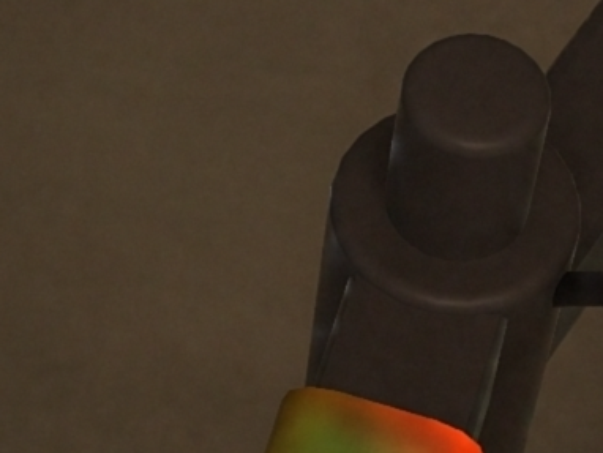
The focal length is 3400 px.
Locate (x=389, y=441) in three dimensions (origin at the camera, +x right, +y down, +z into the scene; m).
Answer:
(0.009, 0.023, 0.359)

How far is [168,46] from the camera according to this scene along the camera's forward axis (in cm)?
182.2

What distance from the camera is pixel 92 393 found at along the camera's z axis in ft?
5.598

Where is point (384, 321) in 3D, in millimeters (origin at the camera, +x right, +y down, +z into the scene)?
(9, 10, 368)

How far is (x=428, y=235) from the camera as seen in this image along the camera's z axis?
1.207 ft

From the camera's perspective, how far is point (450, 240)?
367 mm

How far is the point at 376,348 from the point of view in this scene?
14.43 inches

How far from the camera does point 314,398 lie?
1.187 feet

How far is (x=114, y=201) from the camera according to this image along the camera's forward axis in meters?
1.768

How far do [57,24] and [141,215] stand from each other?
12.8 centimetres

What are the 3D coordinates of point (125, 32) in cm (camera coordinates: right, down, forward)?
(-9.4, -10.4, 182.5)

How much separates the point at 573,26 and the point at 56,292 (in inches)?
12.85

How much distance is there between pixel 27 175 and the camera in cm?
177.3

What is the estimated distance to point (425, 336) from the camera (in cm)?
36.8
